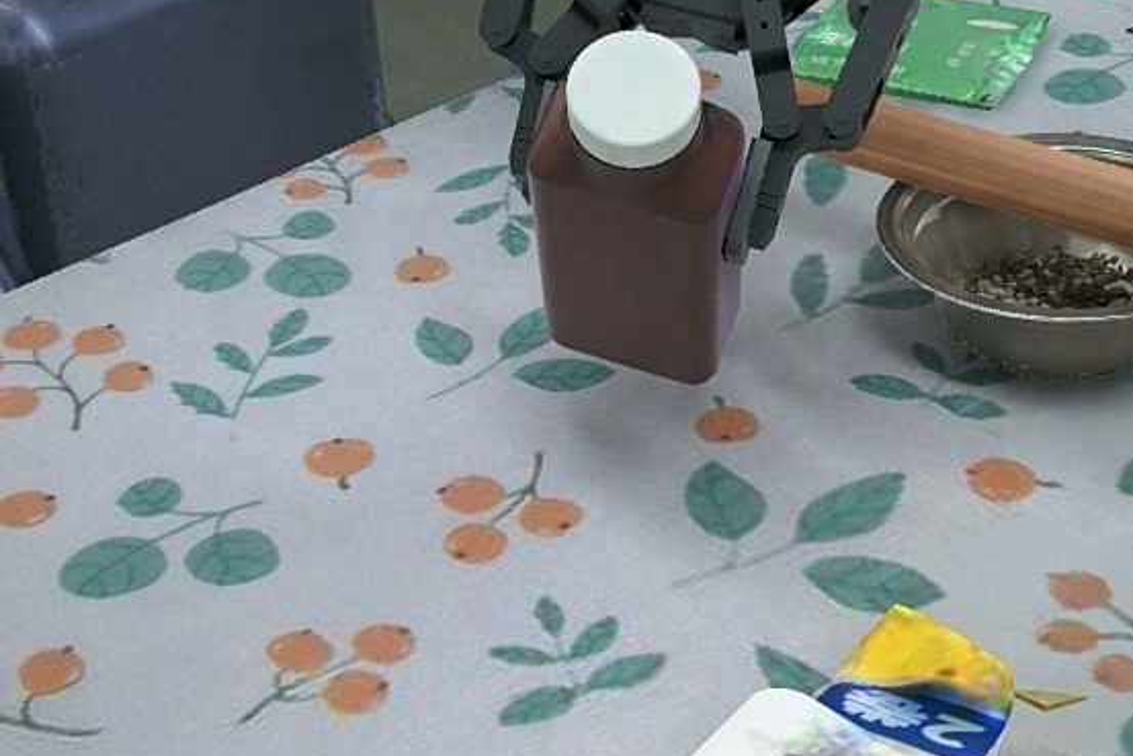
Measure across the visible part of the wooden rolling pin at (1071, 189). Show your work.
Actual size ≈ 2.7 cm
Edges: (1060, 229), (1082, 155)
Apparent size = √((1082 − 1060)² + (229 − 155)²) = 77 px
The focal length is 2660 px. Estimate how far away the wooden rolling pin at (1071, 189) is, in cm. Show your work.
Distance from the camera = focal length × actual size / apparent size = 2660 × 2.7 / 77 = 93.3 cm
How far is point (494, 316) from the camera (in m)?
1.002
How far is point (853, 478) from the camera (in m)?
0.900
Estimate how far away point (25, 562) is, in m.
0.885
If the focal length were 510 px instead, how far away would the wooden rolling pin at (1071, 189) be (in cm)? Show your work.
Distance from the camera = focal length × actual size / apparent size = 510 × 2.7 / 77 = 17.9 cm
